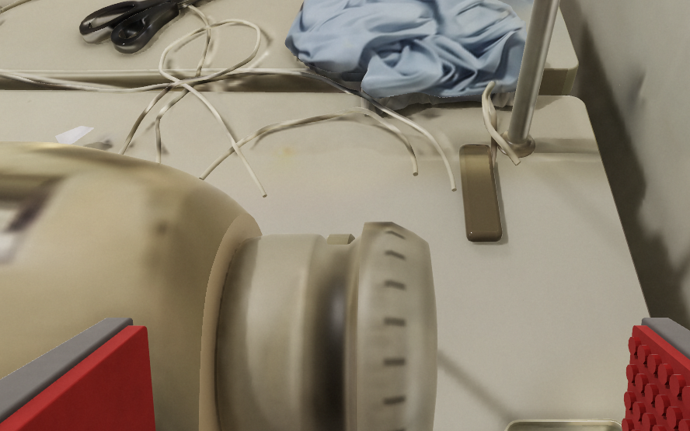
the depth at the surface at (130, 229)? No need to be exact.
15 cm.

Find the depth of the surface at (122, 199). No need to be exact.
16 cm.

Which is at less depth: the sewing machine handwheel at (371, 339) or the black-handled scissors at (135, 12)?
The sewing machine handwheel.

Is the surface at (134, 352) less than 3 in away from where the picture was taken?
No.

